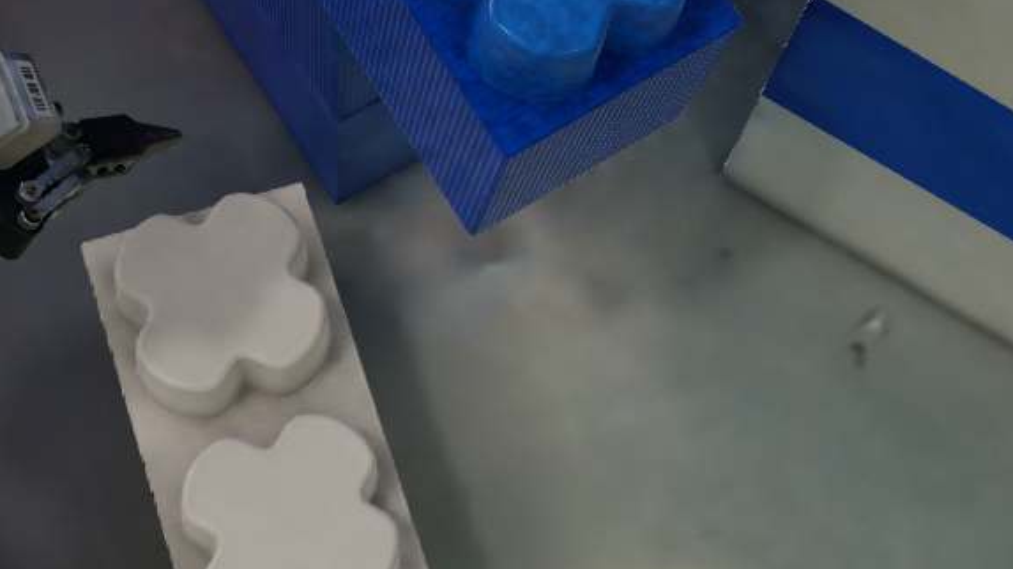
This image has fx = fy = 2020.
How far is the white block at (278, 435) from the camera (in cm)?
125.9
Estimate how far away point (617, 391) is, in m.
1.46
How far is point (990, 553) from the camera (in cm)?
144.0
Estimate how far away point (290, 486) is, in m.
1.21
